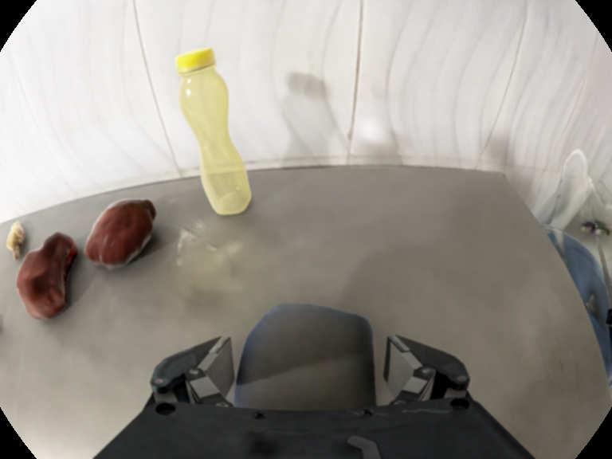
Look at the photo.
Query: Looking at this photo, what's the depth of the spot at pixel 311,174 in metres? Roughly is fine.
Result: 0.31
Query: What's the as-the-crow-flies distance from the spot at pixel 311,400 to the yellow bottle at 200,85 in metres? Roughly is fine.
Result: 0.22
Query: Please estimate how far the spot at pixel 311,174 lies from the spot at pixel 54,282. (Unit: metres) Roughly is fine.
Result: 0.35
